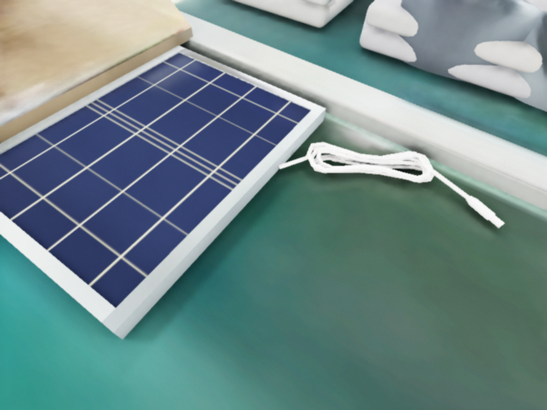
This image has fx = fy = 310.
[INFO] lens-to-spot at (414, 81) distance: 30 centimetres
[INFO] the spot at (360, 58) compared to the spot at (235, 259), nearer: The spot at (235, 259)
[INFO] the solar panel at (108, 228) distance to camera: 19 centimetres
[INFO] the spot at (37, 300) z-depth: 17 centimetres
